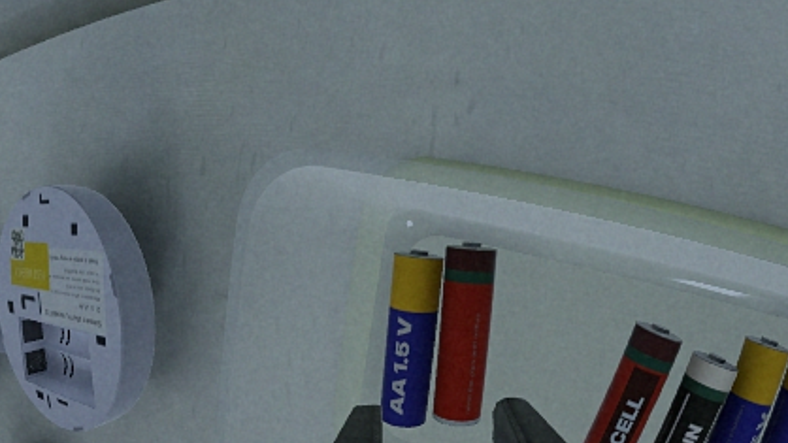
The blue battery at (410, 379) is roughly 0.013 meters across.
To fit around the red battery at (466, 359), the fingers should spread 0.014 meters.
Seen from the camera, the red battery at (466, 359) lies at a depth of 0.136 meters.
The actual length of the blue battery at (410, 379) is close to 0.050 meters.
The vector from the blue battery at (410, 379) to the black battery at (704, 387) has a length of 0.080 meters.
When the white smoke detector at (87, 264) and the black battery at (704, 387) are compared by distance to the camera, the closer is the black battery.
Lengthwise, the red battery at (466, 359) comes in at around 0.050 meters.
